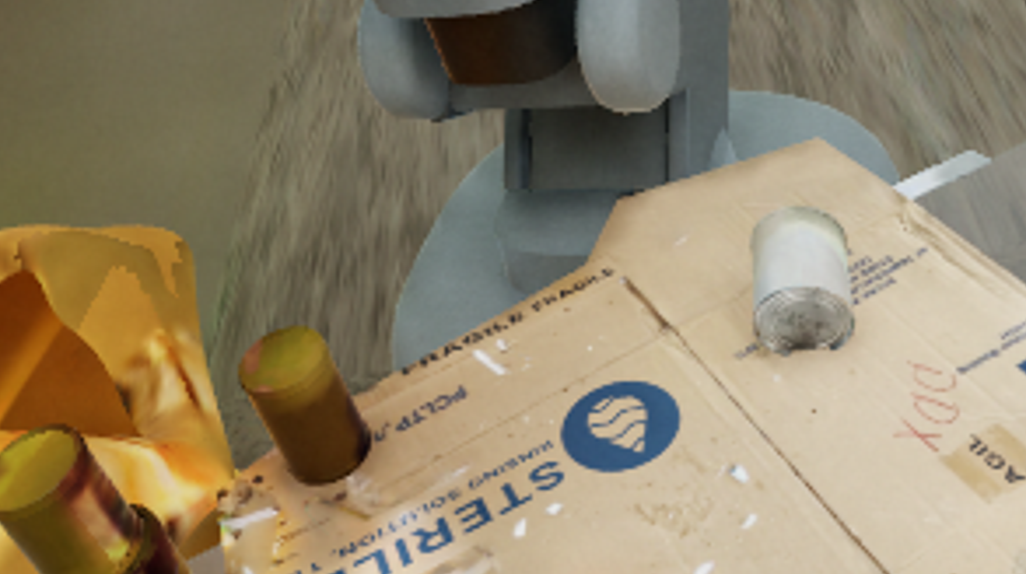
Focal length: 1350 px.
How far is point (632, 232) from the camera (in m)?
1.19
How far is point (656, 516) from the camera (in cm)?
94.2
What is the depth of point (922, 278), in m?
1.05
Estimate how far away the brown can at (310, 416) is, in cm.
103.1
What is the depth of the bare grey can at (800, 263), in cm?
103.8
